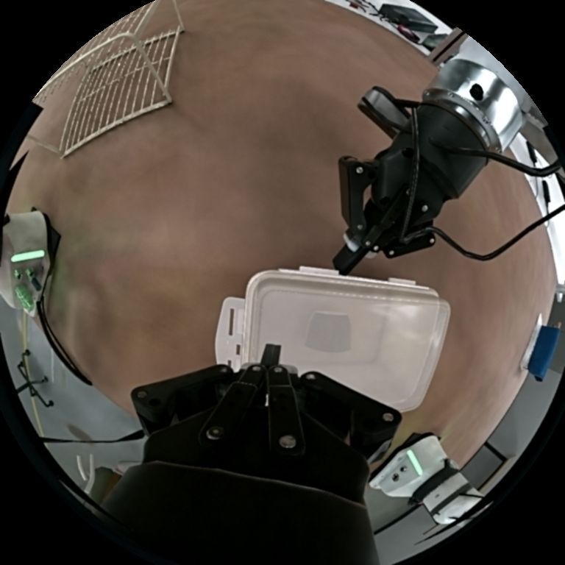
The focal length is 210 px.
left/right distance from the fingertips to pixel 343,262
Use cm. 6.2 cm right
From the wrist cam's point of view, where is pixel 90,265 relative to the gripper's aim, horizontally and vertically (cm)? 32.3 cm left, 7.4 cm up
Give me the side offset to pixel 292,246, measured from the fingertips. Use cm. 1.4 cm right
How far away along the pointing direction is pixel 292,246 from the gripper fingertips (cm)? Approx. 13.9 cm
How far should I advance the hand so its fingertips are level with pixel 90,265 (cm)? Approx. 9.2 cm
